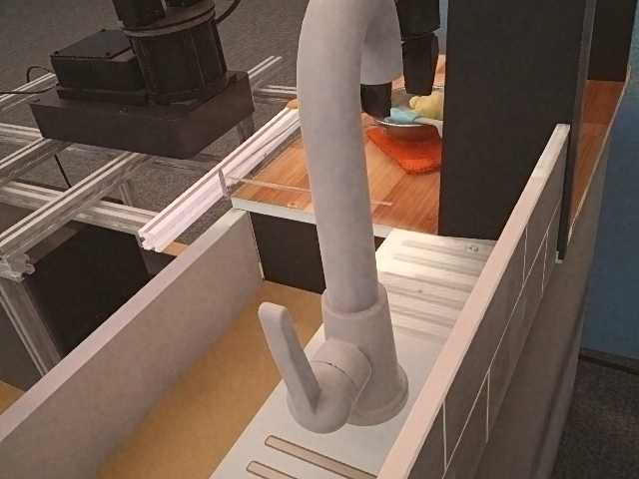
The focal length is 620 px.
Give the depth of the tap lever at (323,387) relative to the camera. Measure in meters. Just the number.
Answer:
0.292
Tell me the distance from the camera to the surface at (22,365). Measure in meters. Just the number.
Answer:
0.834
camera to the surface at (176,169) distance pls
Measure in meters. Just the number.
Answer:
0.711
Checking: how far is the tap spout at (340,45) from my camera right now (meters)? Just the number.
Answer:
0.244
Which is further into the scene, the surface at (159,211) or the surface at (210,148)?
Answer:
surface at (210,148)
is the surface at (534,415) closer than 1 m to the camera
Answer:
Yes
